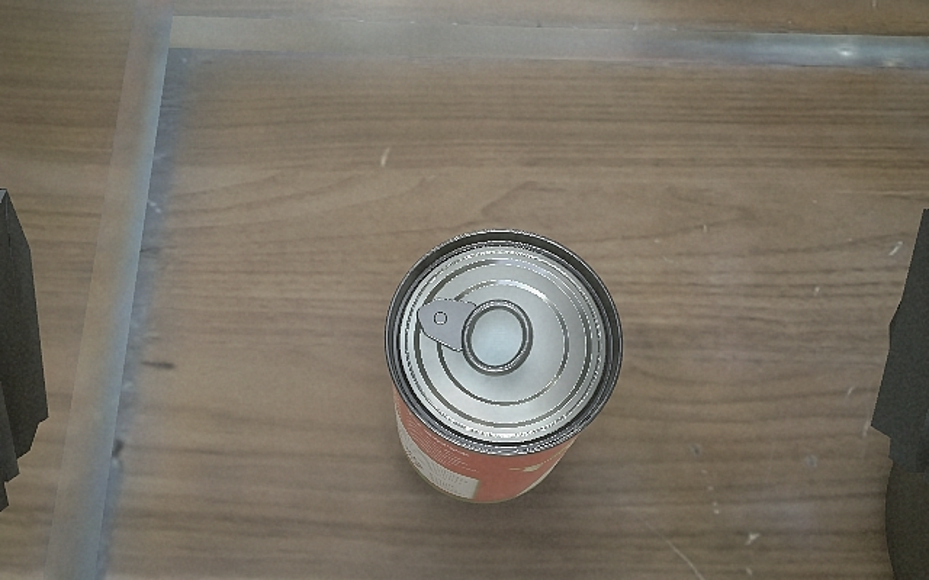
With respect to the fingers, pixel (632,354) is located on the right.
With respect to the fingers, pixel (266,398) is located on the left.
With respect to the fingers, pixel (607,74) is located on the right.
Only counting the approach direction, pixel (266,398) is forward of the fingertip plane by 22.4 cm.
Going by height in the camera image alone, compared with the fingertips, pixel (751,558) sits lower.
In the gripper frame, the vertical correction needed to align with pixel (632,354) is 12.9 cm down.
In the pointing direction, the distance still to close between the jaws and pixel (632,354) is 23.8 cm.
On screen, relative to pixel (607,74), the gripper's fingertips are lower.
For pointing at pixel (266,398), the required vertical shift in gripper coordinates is down.
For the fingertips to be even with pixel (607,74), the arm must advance 33.4 cm.
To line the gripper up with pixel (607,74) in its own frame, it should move 7.5 cm right and 3.2 cm down.
